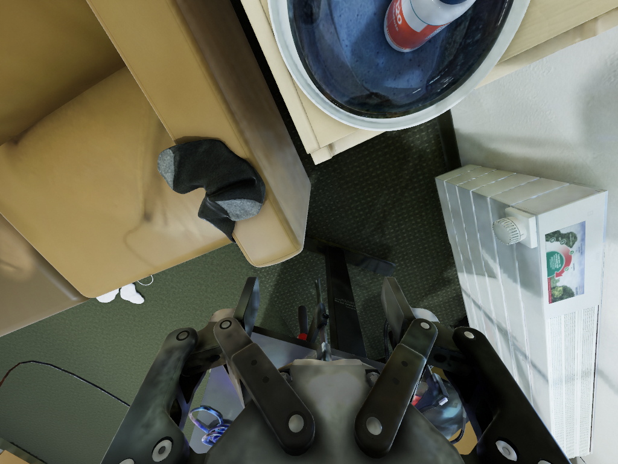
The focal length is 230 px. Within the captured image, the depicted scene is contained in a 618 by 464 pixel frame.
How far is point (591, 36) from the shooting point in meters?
0.27

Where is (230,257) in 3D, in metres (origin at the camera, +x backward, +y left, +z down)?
(-1.243, 0.424, 0.136)

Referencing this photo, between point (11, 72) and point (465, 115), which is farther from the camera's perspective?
point (465, 115)

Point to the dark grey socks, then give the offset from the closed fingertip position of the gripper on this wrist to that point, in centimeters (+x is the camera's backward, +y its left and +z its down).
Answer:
(224, 178), offset (-16.9, 13.5, -11.3)

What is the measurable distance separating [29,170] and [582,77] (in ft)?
4.08

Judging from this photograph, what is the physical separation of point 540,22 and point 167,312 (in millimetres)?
1780

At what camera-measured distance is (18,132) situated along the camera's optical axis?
1.860 feet

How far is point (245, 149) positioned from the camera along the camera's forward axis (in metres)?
0.35

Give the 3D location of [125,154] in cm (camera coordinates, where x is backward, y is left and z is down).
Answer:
(-57.4, 45.9, -19.3)

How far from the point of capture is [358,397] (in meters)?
0.09

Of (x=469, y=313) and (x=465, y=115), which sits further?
(x=469, y=313)

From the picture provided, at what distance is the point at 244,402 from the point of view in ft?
0.33

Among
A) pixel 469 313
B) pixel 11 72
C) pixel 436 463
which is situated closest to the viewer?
pixel 436 463

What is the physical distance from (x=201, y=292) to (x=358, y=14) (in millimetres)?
1424

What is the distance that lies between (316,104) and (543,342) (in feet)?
2.75

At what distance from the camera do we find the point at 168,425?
0.250 ft

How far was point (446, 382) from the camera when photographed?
18.94 inches

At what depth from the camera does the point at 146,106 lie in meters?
0.53
